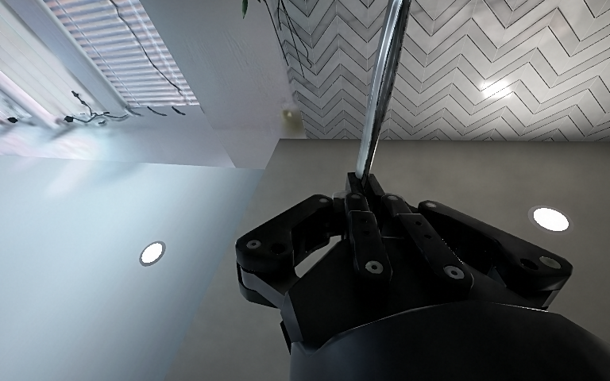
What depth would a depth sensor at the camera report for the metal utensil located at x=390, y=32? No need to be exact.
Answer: About 10 centimetres from the camera.
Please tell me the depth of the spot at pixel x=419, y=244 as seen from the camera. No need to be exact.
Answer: Depth: 9 centimetres.
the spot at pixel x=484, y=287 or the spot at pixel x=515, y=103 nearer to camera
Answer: The spot at pixel x=484, y=287 is closer.
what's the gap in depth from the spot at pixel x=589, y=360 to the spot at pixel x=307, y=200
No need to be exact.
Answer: Just about 9 centimetres.
